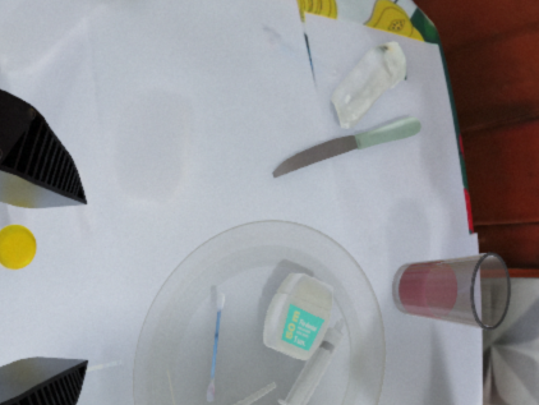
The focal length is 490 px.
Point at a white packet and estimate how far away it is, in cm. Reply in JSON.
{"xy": [391, 65], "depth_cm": 45.8}
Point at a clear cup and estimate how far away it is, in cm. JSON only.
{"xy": [447, 295], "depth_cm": 40.3}
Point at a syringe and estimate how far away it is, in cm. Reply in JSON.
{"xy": [322, 351], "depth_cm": 39.2}
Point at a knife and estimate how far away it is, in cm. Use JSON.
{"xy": [400, 125], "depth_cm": 46.4}
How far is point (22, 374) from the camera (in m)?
0.14
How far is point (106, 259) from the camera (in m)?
0.32
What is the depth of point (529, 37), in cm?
50.9
